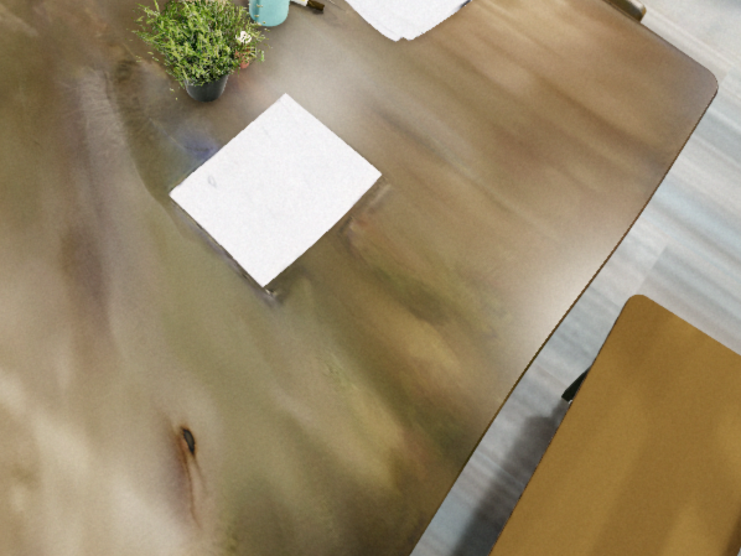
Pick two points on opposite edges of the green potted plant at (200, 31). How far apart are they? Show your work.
True size ≈ 14.2 cm
Edge pixels: (166, 62), (233, 4)
Size in pixels = √((233 − 166)² + (62 − 4)²) = 89 px
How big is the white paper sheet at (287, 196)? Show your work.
True size ≈ 22.5 cm
Edge pixels: (231, 141), (324, 233)
Size in pixels = √((324 − 231)² + (233 − 141)²) = 131 px
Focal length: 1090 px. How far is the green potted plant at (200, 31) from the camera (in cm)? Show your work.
Distance = focal length × true size / size in pixels = 1090 × 14.2 / 89 = 173.9 cm
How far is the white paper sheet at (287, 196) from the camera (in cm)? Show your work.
Distance = focal length × true size / size in pixels = 1090 × 22.5 / 131 = 187.2 cm
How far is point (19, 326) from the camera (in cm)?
162.7
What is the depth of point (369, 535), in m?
1.560
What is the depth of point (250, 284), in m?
1.720
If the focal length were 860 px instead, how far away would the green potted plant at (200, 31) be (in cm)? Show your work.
Distance = focal length × true size / size in pixels = 860 × 14.2 / 89 = 137.2 cm
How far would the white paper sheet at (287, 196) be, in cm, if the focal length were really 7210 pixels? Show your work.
Distance = focal length × true size / size in pixels = 7210 × 22.5 / 131 = 1238.4 cm
